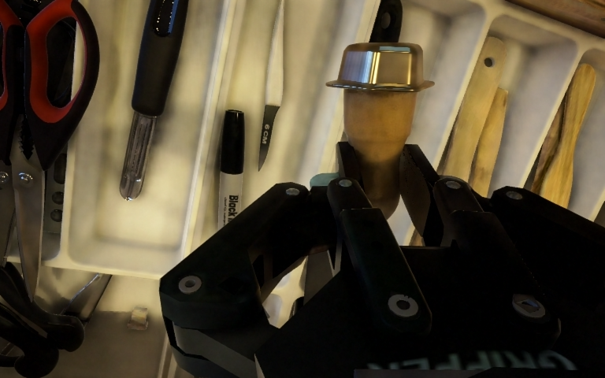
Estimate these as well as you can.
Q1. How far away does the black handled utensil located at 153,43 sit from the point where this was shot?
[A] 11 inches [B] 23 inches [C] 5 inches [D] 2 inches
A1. A

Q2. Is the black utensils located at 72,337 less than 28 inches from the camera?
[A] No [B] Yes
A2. B

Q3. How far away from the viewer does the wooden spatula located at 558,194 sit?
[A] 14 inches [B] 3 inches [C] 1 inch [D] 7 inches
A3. A

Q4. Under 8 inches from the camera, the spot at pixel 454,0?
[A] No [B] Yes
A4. A

